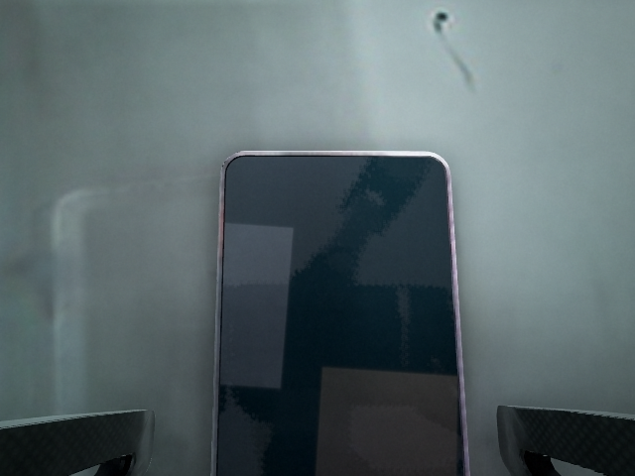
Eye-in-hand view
<question>What's the distance from my viewpoint to the spot at pixel (171,220)? Measure in mm.</question>
<answer>95</answer>
<question>Depth reading at the spot at pixel (535,231)? Measure in mm.</question>
<answer>96</answer>
<question>What is the distance between the spot at pixel (276,124) and the spot at pixel (403,469), measured point to point? Measure in mm.</question>
<answer>117</answer>
<question>Tell me the distance between the camera and the spot at pixel (274,281). Measure in mm.</question>
<answer>83</answer>
<question>How far would I have to move to get from the spot at pixel (344,245) to the spot at pixel (370,317) in a straight line? Measure in mm.</question>
<answer>23</answer>
<question>How far is the spot at pixel (370,317) from me, looking through this camera? Measure in mm.</question>
<answer>82</answer>
